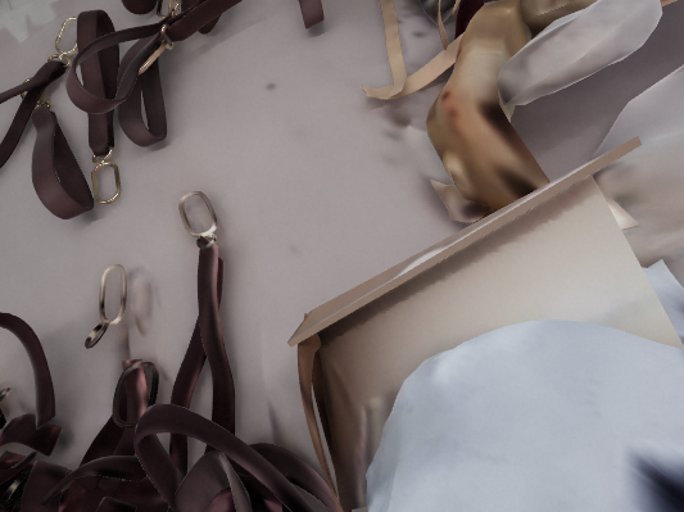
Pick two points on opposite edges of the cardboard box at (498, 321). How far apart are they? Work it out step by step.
Actual size ≈ 15.4 cm
Edges: (325, 407), (634, 255)
Apparent size = sqrt((634 - 325)^2 + (407 - 255)^2) = 344 px
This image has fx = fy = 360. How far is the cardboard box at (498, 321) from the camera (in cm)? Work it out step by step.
Depth = focal length * actual size / apparent size = 360 * 15.4 / 344 = 16.1 cm
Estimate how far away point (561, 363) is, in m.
0.13
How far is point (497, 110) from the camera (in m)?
0.22
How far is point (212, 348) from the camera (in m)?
0.25
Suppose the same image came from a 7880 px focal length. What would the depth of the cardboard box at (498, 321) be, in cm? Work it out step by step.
Depth = focal length * actual size / apparent size = 7880 * 15.4 / 344 = 352.8 cm
